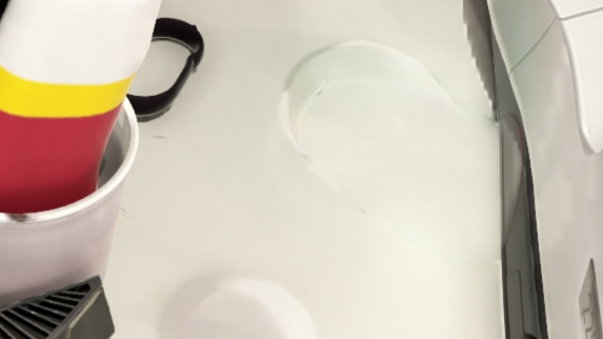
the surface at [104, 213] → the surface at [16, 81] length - 6cm.
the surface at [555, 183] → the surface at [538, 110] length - 4cm.
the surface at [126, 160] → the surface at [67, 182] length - 2cm.
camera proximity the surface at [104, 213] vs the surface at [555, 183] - The surface at [104, 213].
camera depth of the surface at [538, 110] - 67cm.
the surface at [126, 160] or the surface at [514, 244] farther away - The surface at [514, 244].
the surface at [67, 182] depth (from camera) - 51cm.
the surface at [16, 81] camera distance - 47cm.
